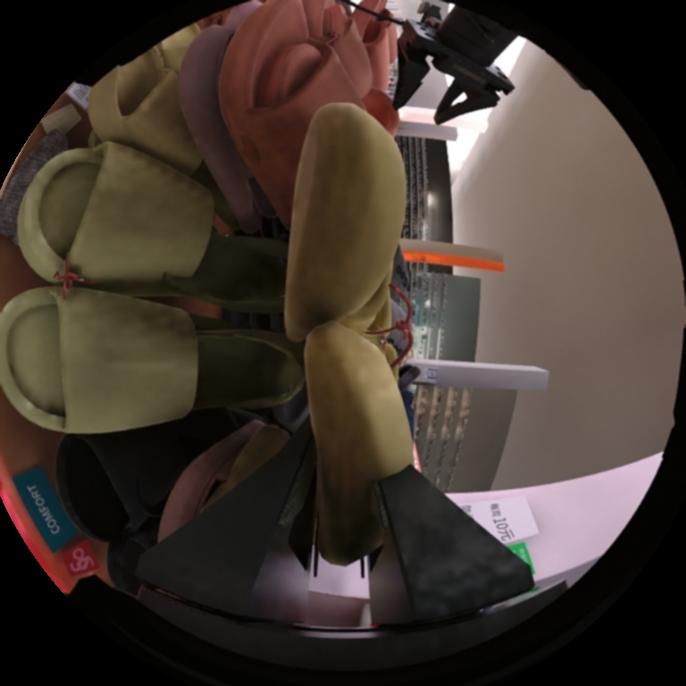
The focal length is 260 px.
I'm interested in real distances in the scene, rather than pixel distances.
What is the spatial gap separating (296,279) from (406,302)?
0.151 feet

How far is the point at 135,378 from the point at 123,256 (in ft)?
0.258

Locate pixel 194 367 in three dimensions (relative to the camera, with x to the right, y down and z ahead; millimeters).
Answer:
(-99, 16, 152)

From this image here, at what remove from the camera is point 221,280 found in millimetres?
236

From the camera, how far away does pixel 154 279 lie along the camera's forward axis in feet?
0.510

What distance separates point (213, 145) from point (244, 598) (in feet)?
0.747

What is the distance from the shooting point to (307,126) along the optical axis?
0.118 metres

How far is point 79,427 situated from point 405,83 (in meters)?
0.360

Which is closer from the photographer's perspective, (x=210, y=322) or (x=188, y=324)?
(x=188, y=324)

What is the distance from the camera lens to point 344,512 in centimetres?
5.6

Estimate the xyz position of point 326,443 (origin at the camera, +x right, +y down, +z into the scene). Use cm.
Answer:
(-0.4, 2.3, 5.7)

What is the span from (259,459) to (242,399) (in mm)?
85

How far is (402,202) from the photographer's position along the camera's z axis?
61 mm

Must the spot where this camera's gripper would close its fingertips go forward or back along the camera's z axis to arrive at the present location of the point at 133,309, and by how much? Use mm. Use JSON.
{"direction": "forward", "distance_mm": 25}

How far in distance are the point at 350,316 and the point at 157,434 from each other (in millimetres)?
223

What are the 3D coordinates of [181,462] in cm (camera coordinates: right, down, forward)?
(-16.8, 12.4, 21.3)

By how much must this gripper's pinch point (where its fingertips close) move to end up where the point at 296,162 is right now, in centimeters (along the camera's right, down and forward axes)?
(-3.1, -15.6, 4.8)

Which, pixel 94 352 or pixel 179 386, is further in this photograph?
pixel 179 386

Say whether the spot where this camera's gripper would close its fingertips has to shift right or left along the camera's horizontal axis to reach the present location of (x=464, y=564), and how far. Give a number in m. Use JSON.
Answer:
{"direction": "right", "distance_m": 0.020}

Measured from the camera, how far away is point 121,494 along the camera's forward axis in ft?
0.420

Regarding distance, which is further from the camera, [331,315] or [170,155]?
[170,155]

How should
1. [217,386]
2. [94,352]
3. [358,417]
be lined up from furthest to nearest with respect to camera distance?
[217,386], [94,352], [358,417]

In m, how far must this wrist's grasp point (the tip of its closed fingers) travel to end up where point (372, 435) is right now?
0.047

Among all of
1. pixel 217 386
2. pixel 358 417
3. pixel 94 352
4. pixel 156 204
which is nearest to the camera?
pixel 358 417

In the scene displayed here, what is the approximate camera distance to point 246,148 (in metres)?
0.131

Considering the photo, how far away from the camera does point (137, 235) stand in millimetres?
121

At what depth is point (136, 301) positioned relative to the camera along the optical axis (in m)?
0.131
